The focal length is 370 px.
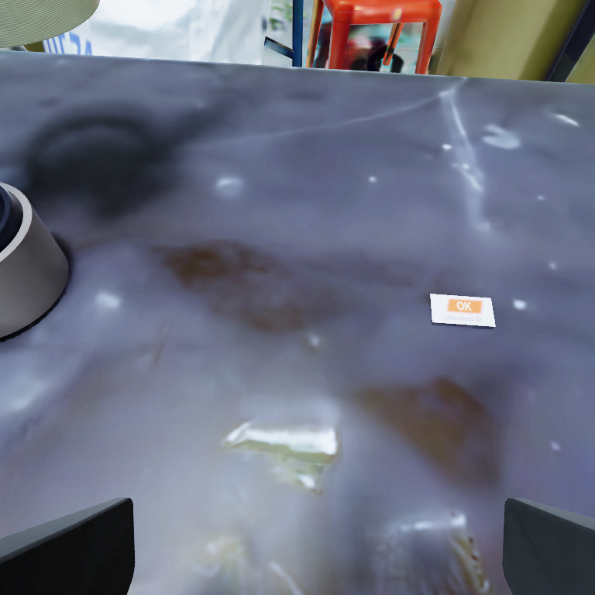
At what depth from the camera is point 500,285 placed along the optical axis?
0.822ft

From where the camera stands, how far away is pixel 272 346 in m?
0.221

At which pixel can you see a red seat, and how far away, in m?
(342, 9), 1.341 m

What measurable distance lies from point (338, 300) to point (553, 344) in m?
0.133

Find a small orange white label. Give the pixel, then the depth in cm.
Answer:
(461, 313), 23.4 cm

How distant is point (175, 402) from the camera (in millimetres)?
202

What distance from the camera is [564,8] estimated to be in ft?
3.839

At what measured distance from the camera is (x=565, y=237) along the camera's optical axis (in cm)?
27.6

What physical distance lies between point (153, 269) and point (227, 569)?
17.4cm

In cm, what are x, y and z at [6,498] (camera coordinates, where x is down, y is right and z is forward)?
(9.4, -13.6, 17.5)

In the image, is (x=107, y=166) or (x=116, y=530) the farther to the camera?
(x=107, y=166)

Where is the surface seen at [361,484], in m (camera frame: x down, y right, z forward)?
(0.092, 0.031, 0.183)

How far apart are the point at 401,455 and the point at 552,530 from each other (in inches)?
5.77

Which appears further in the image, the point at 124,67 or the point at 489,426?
the point at 124,67

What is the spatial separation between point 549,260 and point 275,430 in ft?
0.730

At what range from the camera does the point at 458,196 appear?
0.297 metres

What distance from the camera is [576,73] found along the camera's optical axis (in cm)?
121.8

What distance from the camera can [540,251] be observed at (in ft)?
0.879

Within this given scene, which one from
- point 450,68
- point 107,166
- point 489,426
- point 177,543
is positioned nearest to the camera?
point 177,543
